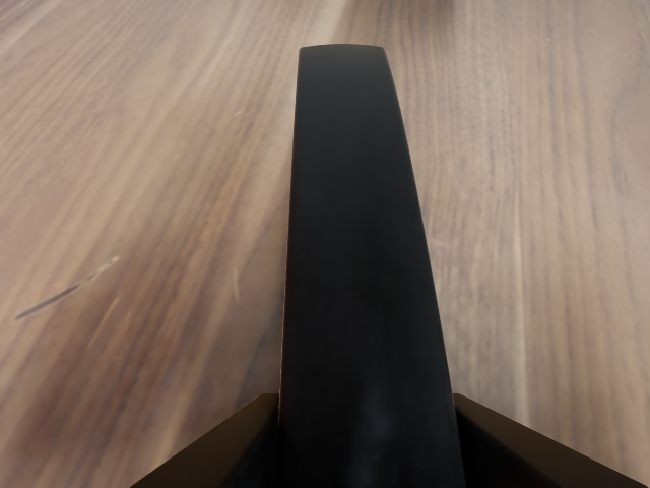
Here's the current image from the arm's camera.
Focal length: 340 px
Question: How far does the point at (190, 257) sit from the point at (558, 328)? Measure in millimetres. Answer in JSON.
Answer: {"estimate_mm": 140}

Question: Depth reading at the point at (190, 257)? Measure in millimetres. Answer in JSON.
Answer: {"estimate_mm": 134}

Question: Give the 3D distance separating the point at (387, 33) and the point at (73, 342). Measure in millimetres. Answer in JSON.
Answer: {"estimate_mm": 224}

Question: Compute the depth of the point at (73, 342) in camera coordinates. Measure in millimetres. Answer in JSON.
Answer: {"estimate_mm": 117}

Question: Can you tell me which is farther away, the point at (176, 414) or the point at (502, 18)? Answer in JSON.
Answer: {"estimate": "point at (502, 18)"}

